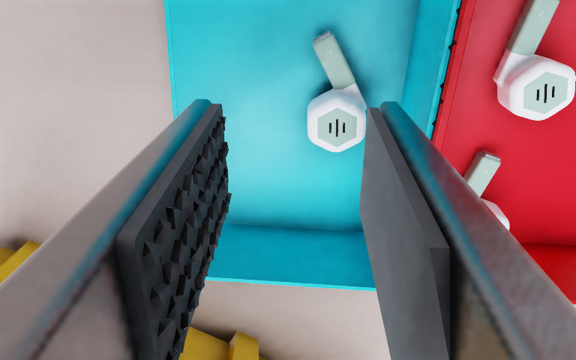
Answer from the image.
Which one's nearer, the earbud at [340, 127] or the surface at [322, 196]?
the earbud at [340, 127]
What depth would a depth sensor at the camera report for the surface at [82, 160]?
approximately 14.3 cm
What distance separates the surface at [82, 160] from the earbud at [340, 127]?
approximately 8.9 cm
Estimate the camera's range to the surface at [309, 7].
approximately 11.6 cm
So how far away from us is the surface at [193, 37] in this picture?
approximately 12.1 cm
What depth does the camera see the surface at [409, 47] at?
approximately 12.0 cm
